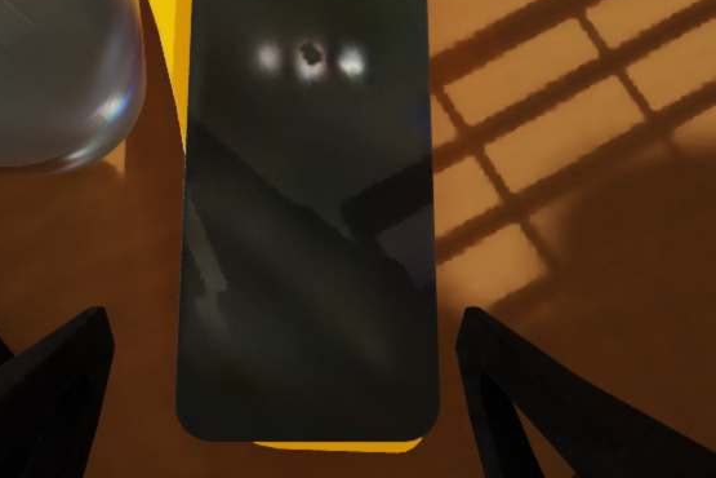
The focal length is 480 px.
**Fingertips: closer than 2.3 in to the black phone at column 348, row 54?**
no

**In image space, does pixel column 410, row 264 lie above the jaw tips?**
yes

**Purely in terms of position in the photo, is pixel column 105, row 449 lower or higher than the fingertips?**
lower

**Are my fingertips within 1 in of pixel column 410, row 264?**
no

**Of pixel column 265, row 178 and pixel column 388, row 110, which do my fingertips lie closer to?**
pixel column 265, row 178

